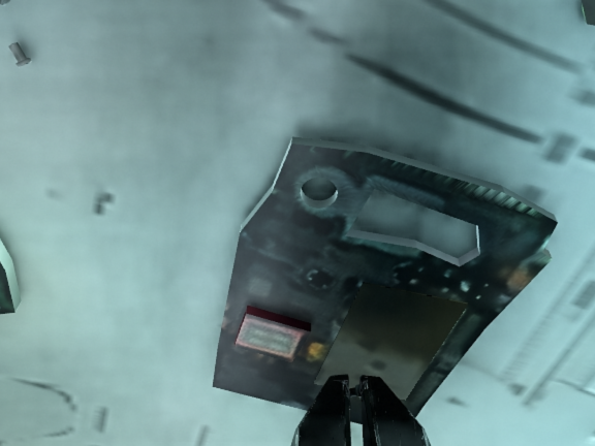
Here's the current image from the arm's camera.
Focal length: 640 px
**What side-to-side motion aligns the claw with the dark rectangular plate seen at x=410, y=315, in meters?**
Right: 0.012 meters.

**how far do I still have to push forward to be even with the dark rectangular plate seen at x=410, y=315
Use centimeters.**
1.2 centimeters.

